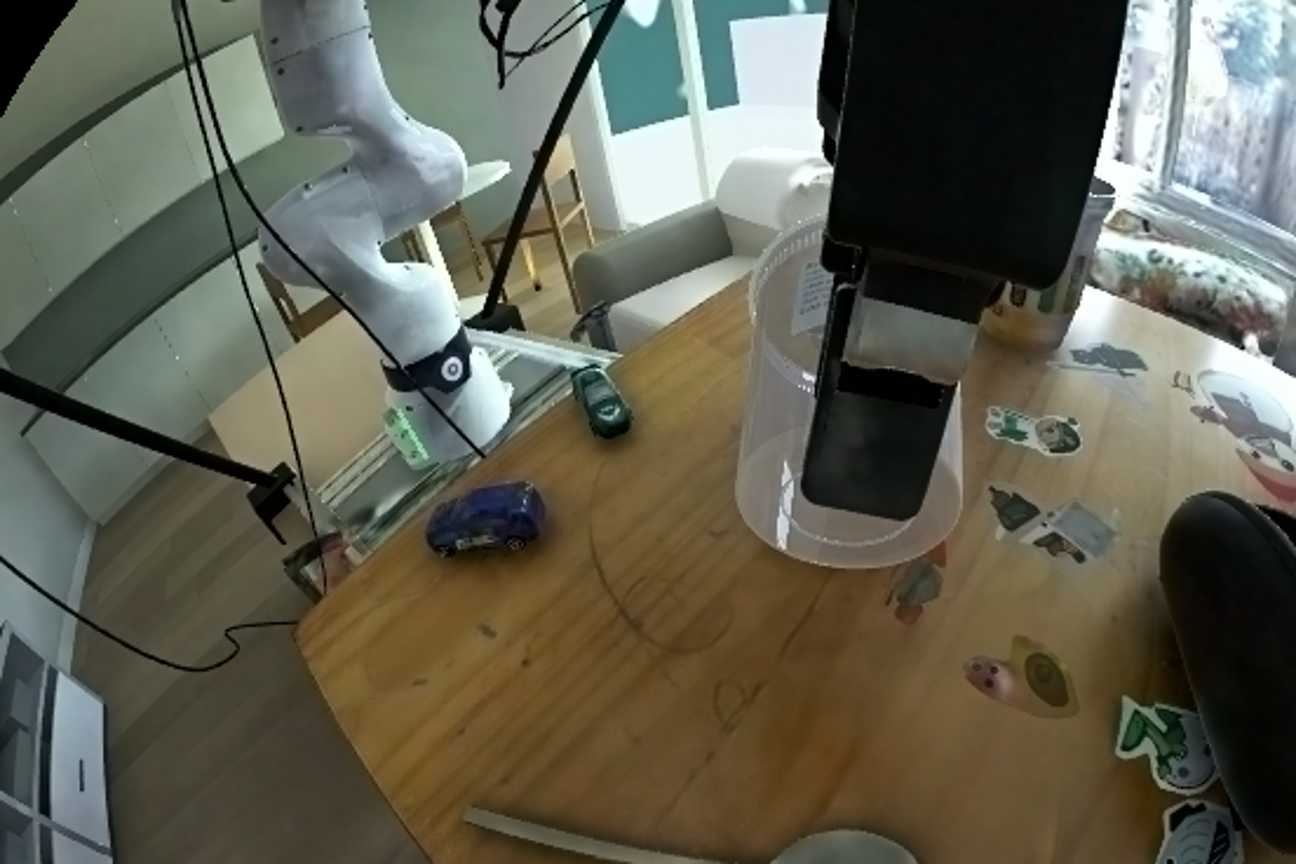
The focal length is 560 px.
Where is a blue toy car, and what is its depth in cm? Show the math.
Pixel: (454, 527)
Endpoints: (481, 488), (489, 549)
Apparent size = sqrt((489 - 481)**2 + (549 - 488)**2) = 62 px
Actual size ~ 3.1 cm
Distance = focal length * actual size / apparent size = 560 * 3.1 / 62 = 28.0 cm
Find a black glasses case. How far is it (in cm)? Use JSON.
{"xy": [1280, 736], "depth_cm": 10.1}
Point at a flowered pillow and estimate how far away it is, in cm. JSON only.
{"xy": [1179, 289], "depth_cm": 92.7}
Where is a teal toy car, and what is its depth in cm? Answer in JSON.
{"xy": [588, 390], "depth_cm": 32.3}
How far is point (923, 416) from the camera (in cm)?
8.5
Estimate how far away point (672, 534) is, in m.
0.266
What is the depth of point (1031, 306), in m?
0.311
